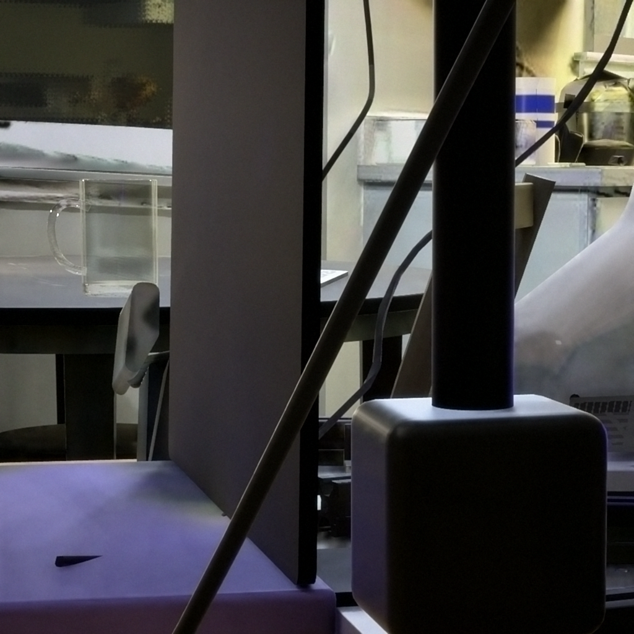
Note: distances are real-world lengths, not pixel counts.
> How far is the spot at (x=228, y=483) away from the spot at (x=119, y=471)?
approx. 151mm
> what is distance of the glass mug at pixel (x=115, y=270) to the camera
approx. 2360mm
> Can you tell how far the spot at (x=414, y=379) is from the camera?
approx. 2294mm
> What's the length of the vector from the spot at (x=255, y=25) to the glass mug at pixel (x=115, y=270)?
approx. 1624mm
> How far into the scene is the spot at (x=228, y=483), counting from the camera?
approx. 815mm
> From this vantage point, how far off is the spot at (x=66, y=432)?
approx. 2314mm
